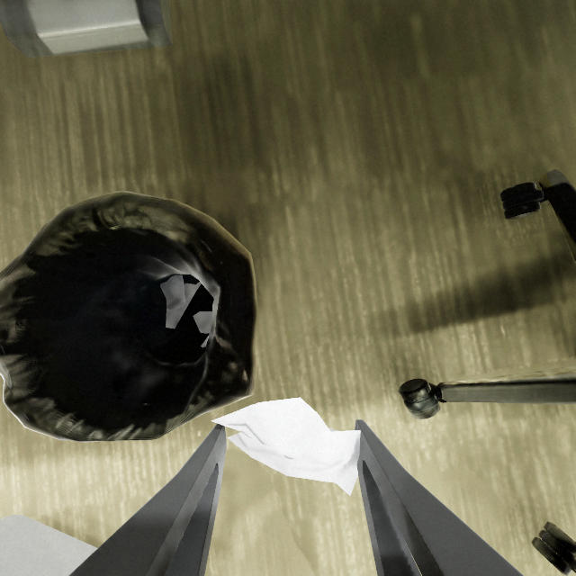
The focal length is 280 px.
How far ahead, along the approach direction, is the bin at 72,355 from the gripper fingers (metres)? No need to be exact.

Roughly 0.18 metres

how far ahead of the gripper tips is the white paper scrap at 173,295 along its axis
Answer in metres. No need to be exact.

Roughly 0.33 metres

What lateral offset do the fingertips have to make up to be aligned with the bin at 72,355 (metres)? No need to be exact.

Left 0.25 metres

how much to nudge the hand left or right for the white paper scrap at 173,295
Answer in metres. No need to be exact.

Left 0.19 metres

